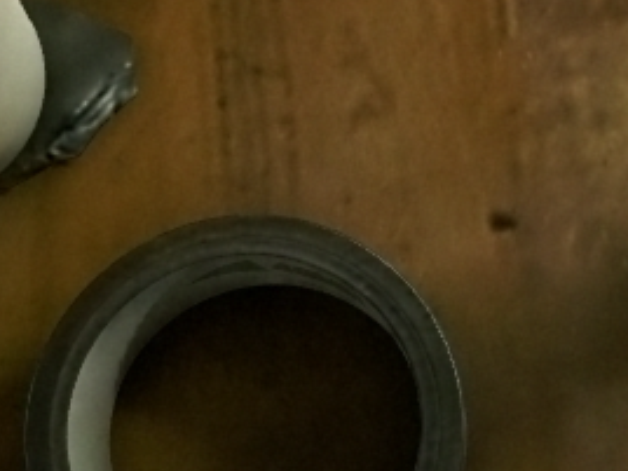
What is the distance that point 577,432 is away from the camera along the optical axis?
369 mm

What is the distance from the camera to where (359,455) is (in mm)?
371

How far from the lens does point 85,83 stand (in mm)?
390

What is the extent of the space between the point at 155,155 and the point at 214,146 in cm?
1.5

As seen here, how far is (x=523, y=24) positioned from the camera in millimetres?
389

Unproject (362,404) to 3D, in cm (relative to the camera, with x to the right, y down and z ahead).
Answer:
(1.2, 4.1, 37.4)

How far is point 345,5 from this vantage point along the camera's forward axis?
0.393 meters

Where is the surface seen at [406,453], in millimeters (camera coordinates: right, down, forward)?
(23, 53, 371)

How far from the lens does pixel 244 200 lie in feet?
1.264

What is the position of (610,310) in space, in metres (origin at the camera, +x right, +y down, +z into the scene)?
(0.073, 0.018, 0.374)

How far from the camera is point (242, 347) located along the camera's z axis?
0.378m

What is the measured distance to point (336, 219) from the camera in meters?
0.383

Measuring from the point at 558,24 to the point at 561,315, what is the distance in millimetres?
74

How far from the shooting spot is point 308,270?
0.340 m

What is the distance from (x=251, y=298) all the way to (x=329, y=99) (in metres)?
0.054
